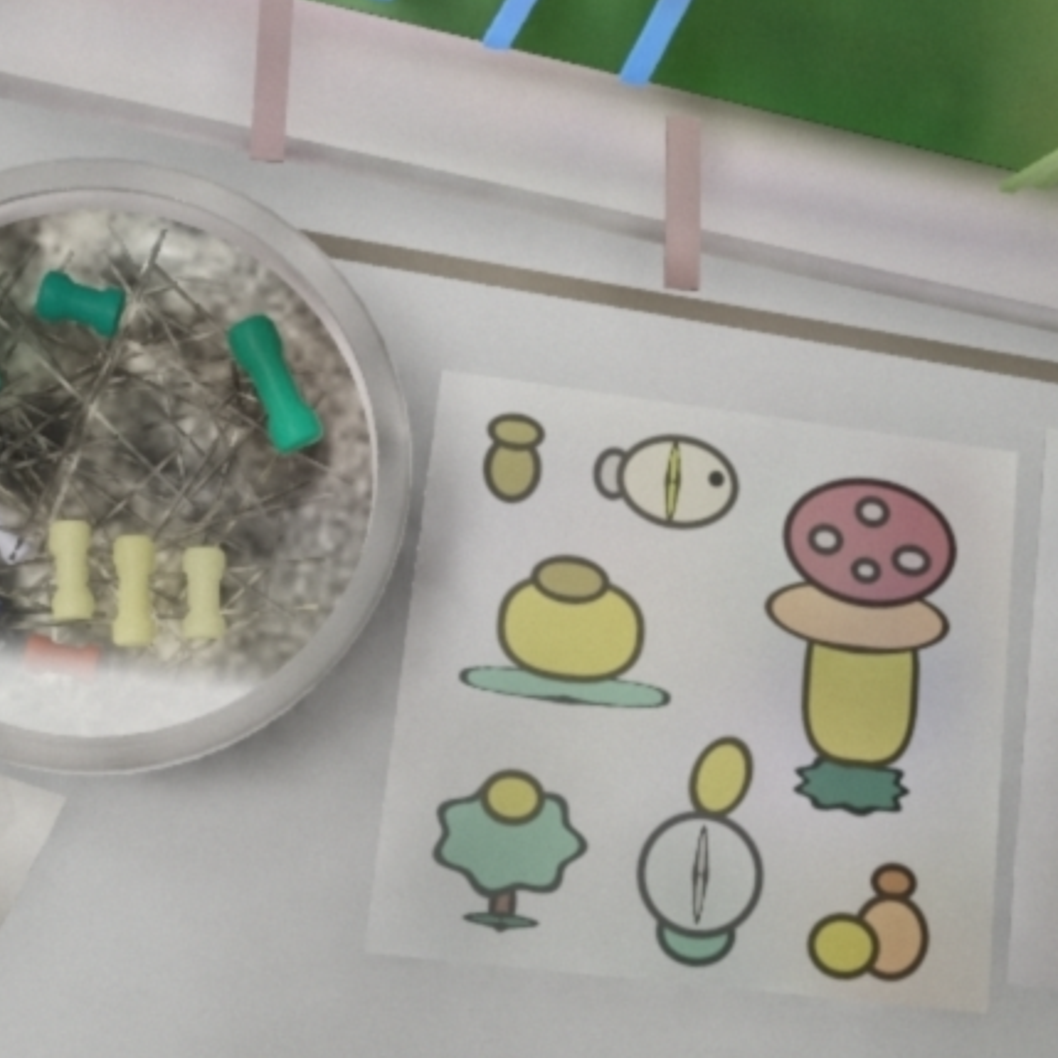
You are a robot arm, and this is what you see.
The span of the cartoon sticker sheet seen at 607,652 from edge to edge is 73 millimetres.
